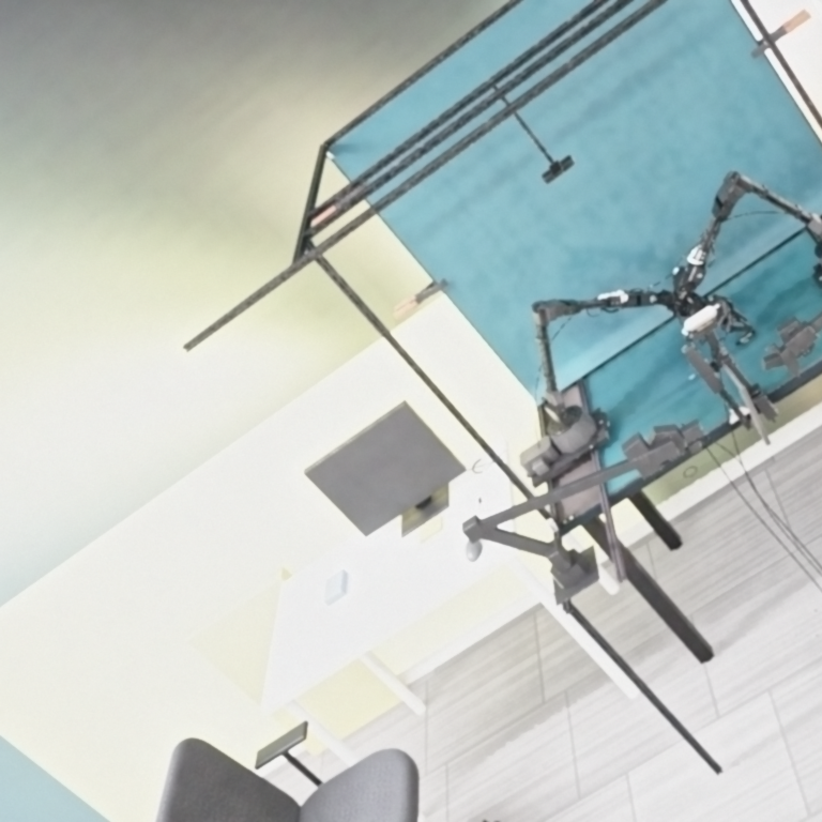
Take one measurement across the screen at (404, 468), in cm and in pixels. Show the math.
Actual size ≈ 42.7 cm
Opposite edges: (340, 513), (444, 441)
Apparent size = √((444 − 340)² + (513 − 441)²) = 126 px
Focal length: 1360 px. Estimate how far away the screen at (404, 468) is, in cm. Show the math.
Depth = focal length × actual size / apparent size = 1360 × 42.7 / 126 = 460.9 cm
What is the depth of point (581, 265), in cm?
425.9
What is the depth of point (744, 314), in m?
4.083
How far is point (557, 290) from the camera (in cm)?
429.3
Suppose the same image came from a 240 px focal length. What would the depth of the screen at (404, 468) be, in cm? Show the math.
Depth = focal length × actual size / apparent size = 240 × 42.7 / 126 = 81.3 cm
